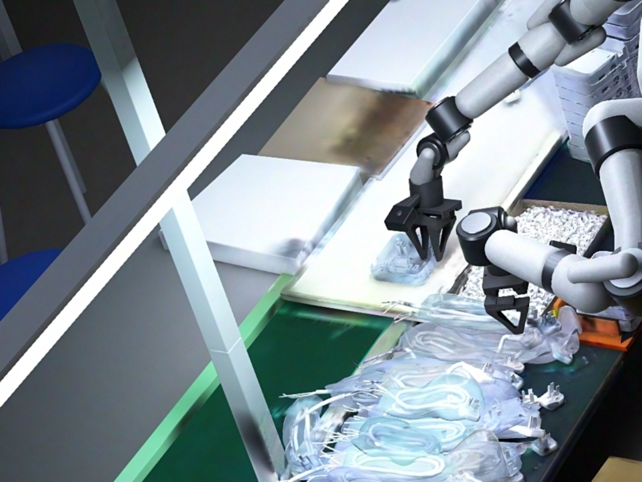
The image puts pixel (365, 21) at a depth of 5.1 metres.
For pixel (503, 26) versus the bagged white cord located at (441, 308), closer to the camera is the bagged white cord located at (441, 308).
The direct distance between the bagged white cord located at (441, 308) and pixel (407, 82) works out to 0.8 metres.
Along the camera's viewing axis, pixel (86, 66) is 5.8 metres out.
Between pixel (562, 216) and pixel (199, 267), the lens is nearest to pixel (199, 267).
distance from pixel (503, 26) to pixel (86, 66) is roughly 1.3 metres
